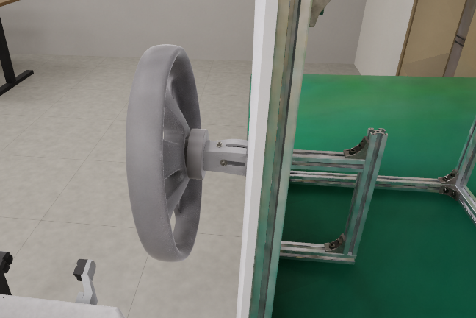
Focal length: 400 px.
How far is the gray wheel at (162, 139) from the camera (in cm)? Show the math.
Real size ≈ 25.9 cm
Opposite edges: (160, 44), (166, 262)
Apparent size = √((166 − 160)² + (262 − 44)²) = 218 px
Distance = focal length × real size / apparent size = 400 × 25.9 / 218 = 47.5 cm
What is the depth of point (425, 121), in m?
1.031
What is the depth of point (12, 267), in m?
1.744
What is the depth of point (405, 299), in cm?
55.0
